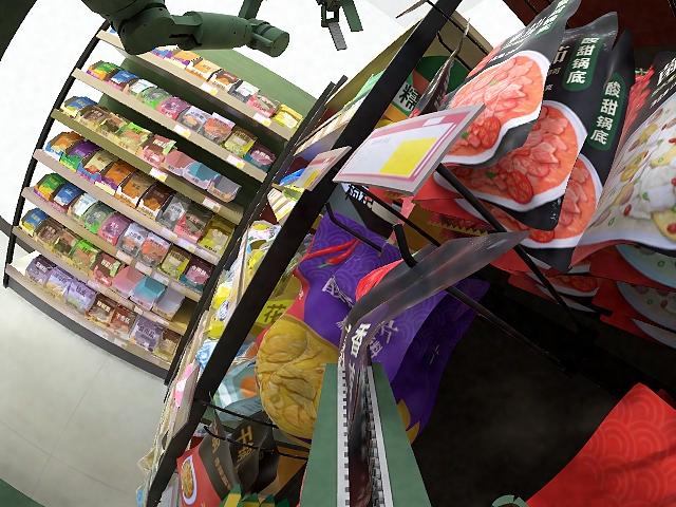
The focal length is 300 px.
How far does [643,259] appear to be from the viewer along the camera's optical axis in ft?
0.384

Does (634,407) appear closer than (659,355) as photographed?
Yes

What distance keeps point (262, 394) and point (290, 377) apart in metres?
0.042

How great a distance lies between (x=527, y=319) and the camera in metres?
0.326

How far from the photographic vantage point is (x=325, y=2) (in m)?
0.463

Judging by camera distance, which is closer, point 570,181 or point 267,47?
point 570,181

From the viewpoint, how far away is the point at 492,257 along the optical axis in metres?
0.086

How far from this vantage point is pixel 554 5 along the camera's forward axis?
142mm

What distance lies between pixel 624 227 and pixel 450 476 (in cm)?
36.7

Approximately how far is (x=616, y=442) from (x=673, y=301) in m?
0.101

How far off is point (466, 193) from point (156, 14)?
46.8 cm

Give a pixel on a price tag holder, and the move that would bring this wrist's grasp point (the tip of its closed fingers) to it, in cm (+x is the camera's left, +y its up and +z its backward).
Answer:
(323, 169), offset (1.9, 12.8, -12.7)

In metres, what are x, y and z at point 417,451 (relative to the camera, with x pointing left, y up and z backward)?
(-0.118, -0.294, -0.368)

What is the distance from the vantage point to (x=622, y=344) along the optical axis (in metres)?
0.207

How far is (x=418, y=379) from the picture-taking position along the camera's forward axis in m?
0.288

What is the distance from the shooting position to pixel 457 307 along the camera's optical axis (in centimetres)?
27.0

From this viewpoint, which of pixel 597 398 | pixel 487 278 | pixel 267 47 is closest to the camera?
pixel 597 398

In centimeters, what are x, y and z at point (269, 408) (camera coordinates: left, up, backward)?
(7.6, -17.2, -29.8)
